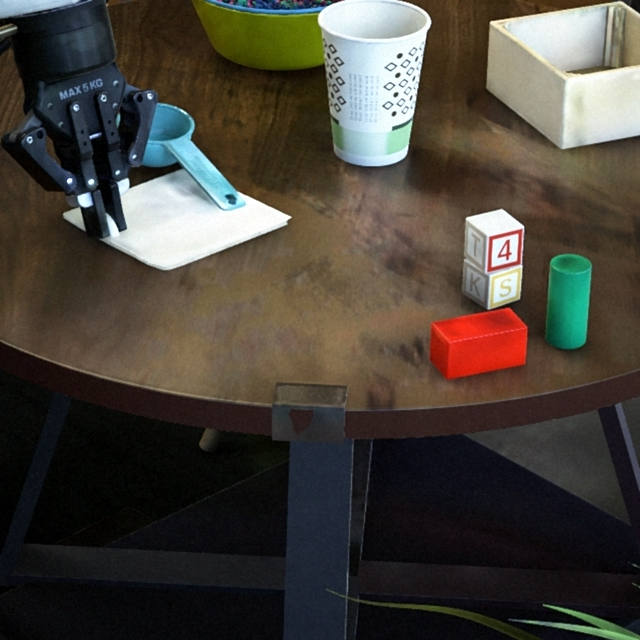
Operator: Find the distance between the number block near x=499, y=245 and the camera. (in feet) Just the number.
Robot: 5.4
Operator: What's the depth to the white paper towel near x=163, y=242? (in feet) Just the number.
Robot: 5.7
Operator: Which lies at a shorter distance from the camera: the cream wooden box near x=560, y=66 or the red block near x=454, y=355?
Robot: red block
